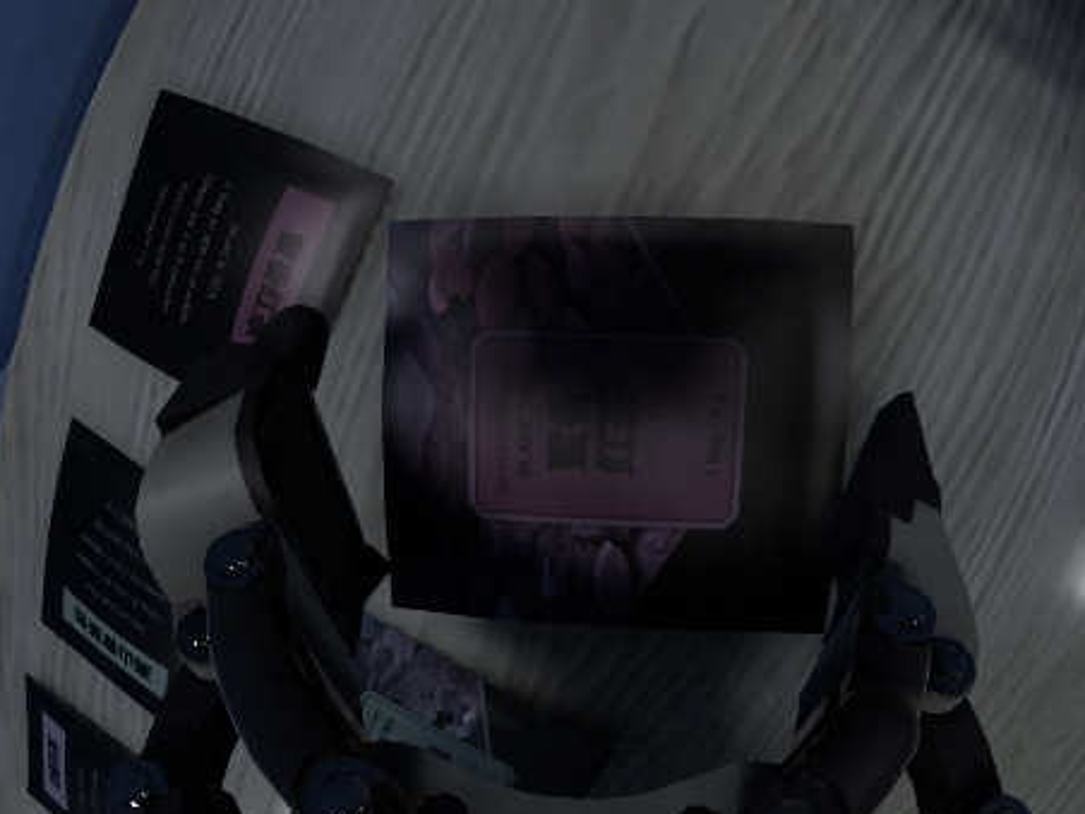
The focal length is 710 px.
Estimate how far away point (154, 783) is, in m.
0.065
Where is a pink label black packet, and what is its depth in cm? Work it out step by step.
Pixel: (536, 404)
Edge pixels: (381, 415), (847, 428)
Apparent size = sqrt((847 - 381)^2 + (428 - 415)^2) = 466 px
True size: about 8.9 cm
Depth = focal length * true size / apparent size = 710 * 8.9 / 466 = 13.6 cm
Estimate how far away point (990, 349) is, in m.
0.165
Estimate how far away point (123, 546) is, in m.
0.192
